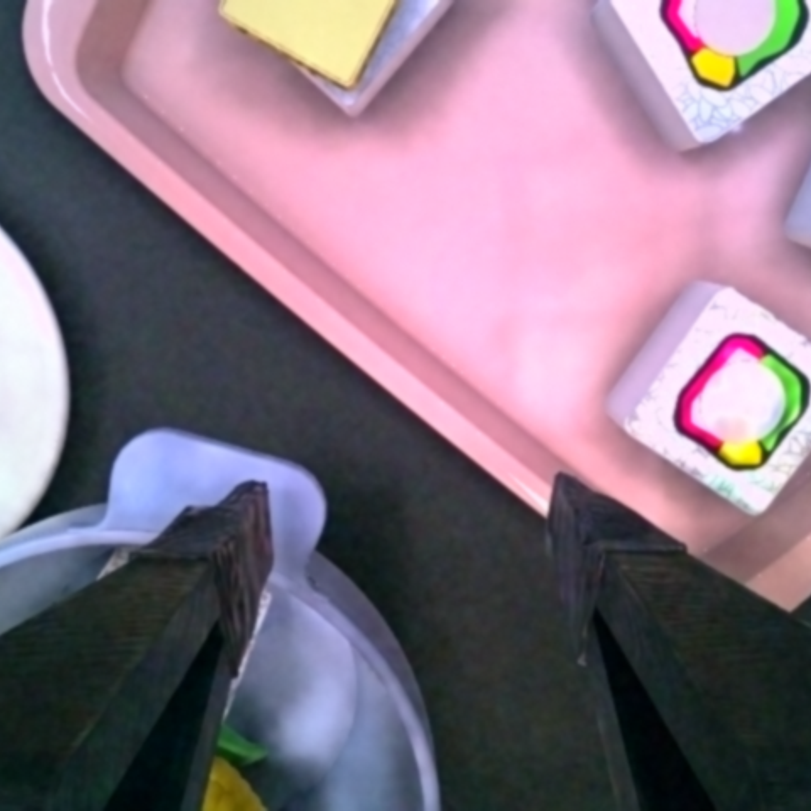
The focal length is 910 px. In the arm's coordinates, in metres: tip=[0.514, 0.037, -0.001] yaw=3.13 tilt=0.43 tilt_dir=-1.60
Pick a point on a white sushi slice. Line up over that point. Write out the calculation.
White sushi slice: at (708, 406)
Spot straight below the gripper: (406, 406)
Error right in the picture ≈ 0.064 m
Error up in the picture ≈ 0.006 m
Picture right, in the arm's axes = (cos(yaw), sin(yaw)) = (cos(3.13), sin(3.13)) = (-1.000, 0.012)
Picture up, in the arm's axes = (-sin(yaw), cos(yaw)) = (-0.012, -1.000)
Move = error right × picture right + error up × picture up = 0.064 × (-1.000, 0.012) + 0.006 × (-0.012, -1.000) = (-0.064, -0.005) m
Goal = tip + move = (0.514, 0.037) + (-0.064, -0.005) = (0.450, 0.032) m
Length of the move = √((-0.064)² + (-0.005)²) = 0.064 m
Already lined up (within 0.02 m)? 0.064 ≥ 0.02, so no
